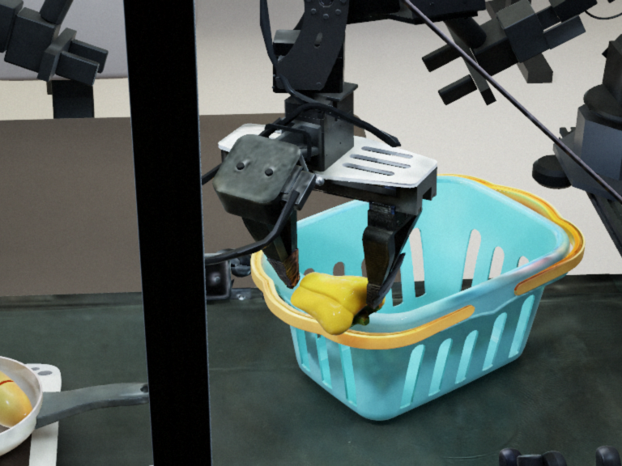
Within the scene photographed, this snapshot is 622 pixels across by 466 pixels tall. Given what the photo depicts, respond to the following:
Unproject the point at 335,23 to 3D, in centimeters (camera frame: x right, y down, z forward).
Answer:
(1.6, -13.3, 86.0)

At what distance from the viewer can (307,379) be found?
1189mm

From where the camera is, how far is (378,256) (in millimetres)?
920

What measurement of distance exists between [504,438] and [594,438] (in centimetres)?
7.4

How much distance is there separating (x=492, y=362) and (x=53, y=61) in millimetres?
491

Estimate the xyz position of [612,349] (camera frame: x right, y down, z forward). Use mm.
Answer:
(274, 105, 1236)

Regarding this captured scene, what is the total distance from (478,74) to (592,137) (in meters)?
0.16

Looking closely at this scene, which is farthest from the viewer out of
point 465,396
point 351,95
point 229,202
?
point 465,396

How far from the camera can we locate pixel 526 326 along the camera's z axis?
1183 millimetres

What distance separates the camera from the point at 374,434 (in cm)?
112.3

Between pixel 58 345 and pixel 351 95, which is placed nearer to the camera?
pixel 351 95

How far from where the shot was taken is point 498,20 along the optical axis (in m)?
1.40

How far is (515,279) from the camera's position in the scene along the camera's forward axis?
1103 mm

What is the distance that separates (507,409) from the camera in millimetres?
1154

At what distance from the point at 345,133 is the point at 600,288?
0.51m

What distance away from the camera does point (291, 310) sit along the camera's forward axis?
107.6cm

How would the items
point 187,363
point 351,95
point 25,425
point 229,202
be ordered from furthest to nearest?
point 25,425 > point 351,95 > point 229,202 > point 187,363

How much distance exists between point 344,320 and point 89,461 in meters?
0.27

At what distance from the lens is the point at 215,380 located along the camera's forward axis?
118.6 cm

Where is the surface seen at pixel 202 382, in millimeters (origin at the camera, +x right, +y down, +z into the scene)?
(-36, 49, 446)

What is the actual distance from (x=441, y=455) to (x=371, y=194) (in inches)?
11.37

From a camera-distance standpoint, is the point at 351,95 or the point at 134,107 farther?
the point at 351,95

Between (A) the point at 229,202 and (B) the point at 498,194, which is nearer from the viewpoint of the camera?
(A) the point at 229,202
